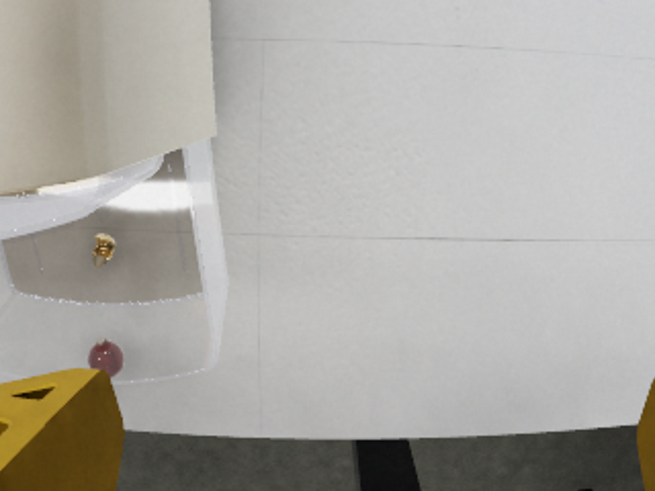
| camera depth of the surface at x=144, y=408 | 33.8 centimeters |
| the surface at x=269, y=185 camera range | 31.3 centimeters |
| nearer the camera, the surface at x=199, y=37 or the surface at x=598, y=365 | the surface at x=199, y=37 |
